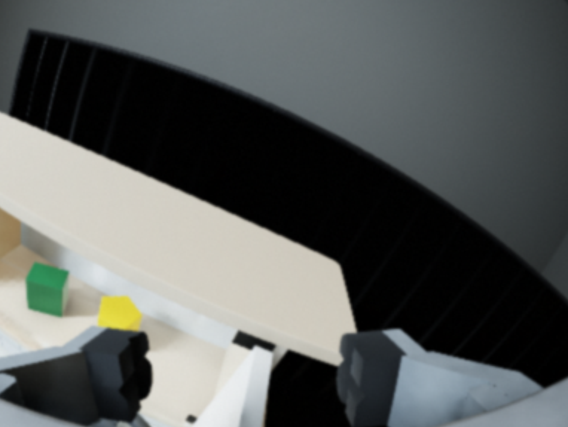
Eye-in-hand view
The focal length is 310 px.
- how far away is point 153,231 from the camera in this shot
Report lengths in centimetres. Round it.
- The depth is 18 centimetres.
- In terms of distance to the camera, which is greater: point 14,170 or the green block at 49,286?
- The green block at 49,286 is further.
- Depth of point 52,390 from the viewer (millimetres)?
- The depth is 39 millimetres.
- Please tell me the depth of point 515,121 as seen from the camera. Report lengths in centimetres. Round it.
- Point 515,121 sits about 134 centimetres away.
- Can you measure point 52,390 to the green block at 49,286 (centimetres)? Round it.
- It comes to 22 centimetres.
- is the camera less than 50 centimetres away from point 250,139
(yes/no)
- No.
